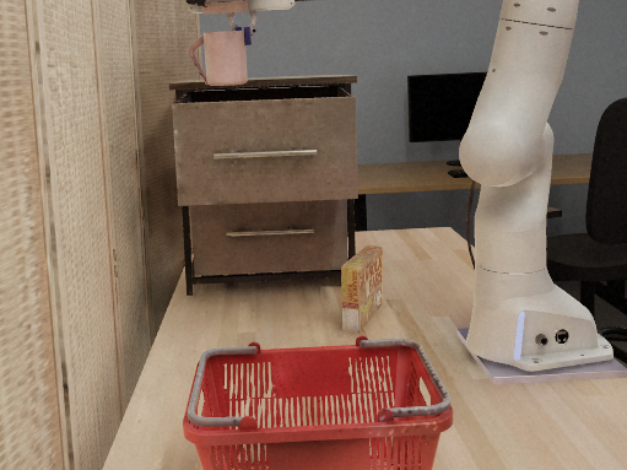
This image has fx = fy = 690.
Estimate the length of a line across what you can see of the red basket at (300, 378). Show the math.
Actual size ≈ 25.7 cm
Edge pixels: (191, 441), (450, 427)
Apparent size = sqrt((450 - 191)^2 + (441 - 427)^2) = 259 px
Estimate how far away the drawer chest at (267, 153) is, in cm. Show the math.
Actual size ≈ 45.1 cm
Edge pixels: (262, 77), (277, 279)
Apparent size = sqrt((277 - 262)^2 + (279 - 77)^2) = 203 px
Distance from the camera = focal length * actual size / apparent size = 690 * 45.1 / 203 = 153.3 cm
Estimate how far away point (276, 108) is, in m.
1.280
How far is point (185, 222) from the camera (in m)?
1.508
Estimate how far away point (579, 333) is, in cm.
107.9
